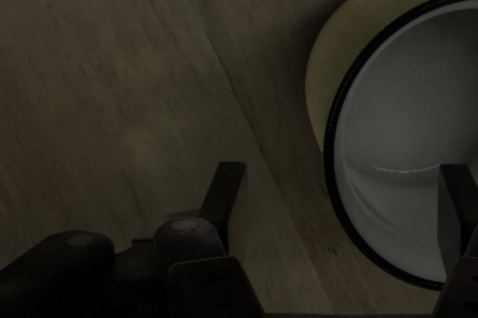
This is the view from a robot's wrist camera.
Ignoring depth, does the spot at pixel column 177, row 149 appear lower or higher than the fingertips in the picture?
In the picture, the spot at pixel column 177, row 149 appears higher than the fingertips.
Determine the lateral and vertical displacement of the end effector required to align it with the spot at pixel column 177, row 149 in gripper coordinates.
Aligning the claw with the spot at pixel column 177, row 149 in the gripper frame takes 6.4cm to the left and 2.6cm down.
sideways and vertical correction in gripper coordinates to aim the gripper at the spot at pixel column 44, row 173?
The alignment correction needed for the spot at pixel column 44, row 173 in the tool frame is 11.3cm to the left and 3.3cm down.
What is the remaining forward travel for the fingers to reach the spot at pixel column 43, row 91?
To be level with the spot at pixel column 43, row 91, the gripper must still advance 10.3cm.
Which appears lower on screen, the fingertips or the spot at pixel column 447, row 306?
The spot at pixel column 447, row 306 is lower in the shot.
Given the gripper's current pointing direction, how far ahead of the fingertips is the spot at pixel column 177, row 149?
The axial distance from the jaws to the spot at pixel column 177, row 149 is 11.1cm.
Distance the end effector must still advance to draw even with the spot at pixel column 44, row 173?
The approach depth from the fingertips to the spot at pixel column 44, row 173 is about 10.2cm.
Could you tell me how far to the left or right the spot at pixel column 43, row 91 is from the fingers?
Measured left/right from the fingertips, the spot at pixel column 43, row 91 sits 11.1cm to the left.
